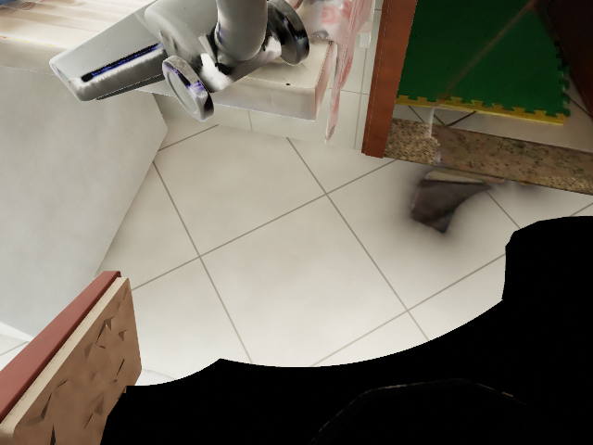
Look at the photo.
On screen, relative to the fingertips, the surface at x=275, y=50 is higher.
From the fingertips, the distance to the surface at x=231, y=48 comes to 30.3 cm.
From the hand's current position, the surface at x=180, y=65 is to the left.
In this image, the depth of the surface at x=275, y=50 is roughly 38.0 cm.
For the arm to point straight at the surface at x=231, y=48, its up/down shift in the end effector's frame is 5.5 cm up.
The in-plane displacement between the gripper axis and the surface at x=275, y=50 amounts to 2.3 cm left and 5.4 cm up.
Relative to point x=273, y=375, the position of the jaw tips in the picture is higher.
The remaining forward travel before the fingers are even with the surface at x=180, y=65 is 29.4 cm.
